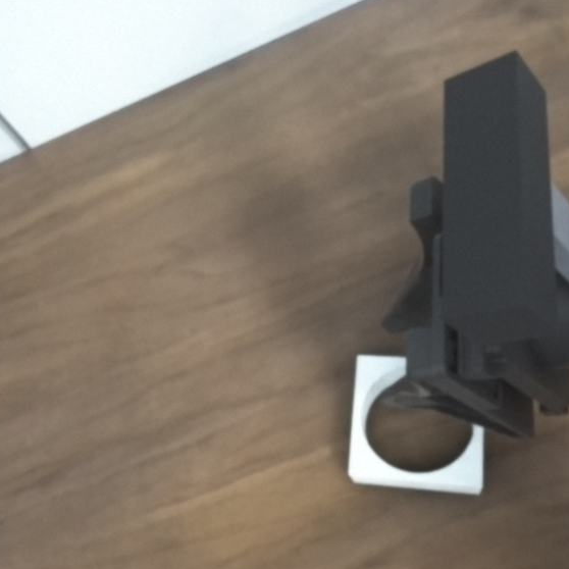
What is the depth value of pixel (80, 414)?
[A] 92.3 cm
[B] 48.3 cm
Answer: [B]
Give the depth of pixel (46, 494) relative to the camera.
[A] 46.3 cm
[B] 22.1 cm
Answer: [A]
As seen in the photo, which lies farther from the camera: pixel (429, 374) or pixel (355, 127)?
[A] pixel (355, 127)
[B] pixel (429, 374)
Answer: [A]
depth check: pixel (214, 27) vs pixel (103, 499), which is farther
[A] pixel (103, 499)
[B] pixel (214, 27)
Answer: [B]
Pixel (214, 27) is how far from pixel (429, 374)?
[A] 56.6 cm
[B] 38.5 cm
[C] 17.8 cm
[D] 26.2 cm
Answer: [B]
Where along the depth axis is pixel (567, 142), counting from the camera?
[A] 180.5 cm
[B] 76.1 cm
[C] 117.2 cm
[D] 49.4 cm
Answer: [D]
How far would I have to move to get from pixel (355, 127) to pixel (46, 494) in a straight line?
[A] 20.6 cm
[B] 33.9 cm
Answer: [B]
